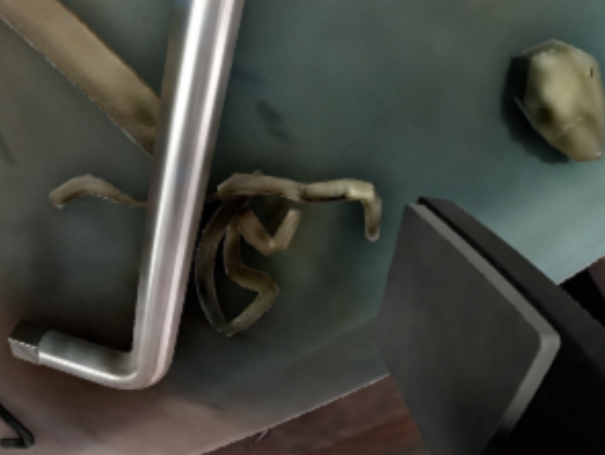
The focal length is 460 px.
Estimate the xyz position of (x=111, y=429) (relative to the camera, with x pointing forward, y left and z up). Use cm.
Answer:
(20.1, 9.5, -10.3)

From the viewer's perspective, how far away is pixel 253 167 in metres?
0.123

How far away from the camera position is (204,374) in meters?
0.172

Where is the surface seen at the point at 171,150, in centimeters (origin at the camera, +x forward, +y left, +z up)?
(10.1, 2.9, 1.8)

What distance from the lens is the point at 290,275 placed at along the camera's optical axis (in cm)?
14.3

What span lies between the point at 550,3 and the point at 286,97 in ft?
0.242

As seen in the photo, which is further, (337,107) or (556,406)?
(337,107)

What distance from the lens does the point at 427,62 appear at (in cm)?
10.7

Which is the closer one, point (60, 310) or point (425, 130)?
point (425, 130)

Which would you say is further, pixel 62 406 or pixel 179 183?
pixel 62 406

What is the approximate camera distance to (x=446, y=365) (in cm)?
5.9

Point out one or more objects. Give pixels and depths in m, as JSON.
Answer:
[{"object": "flat wooden stick", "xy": [101, 83], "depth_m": 0.101}, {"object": "tangled strip", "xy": [238, 185], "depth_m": 0.117}]

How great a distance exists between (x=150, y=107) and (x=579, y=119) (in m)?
0.106

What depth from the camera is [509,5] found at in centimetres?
9.7

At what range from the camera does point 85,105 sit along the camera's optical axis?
110mm

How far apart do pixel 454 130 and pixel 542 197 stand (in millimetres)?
37

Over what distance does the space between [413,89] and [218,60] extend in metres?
0.049

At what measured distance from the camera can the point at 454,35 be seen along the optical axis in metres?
0.103
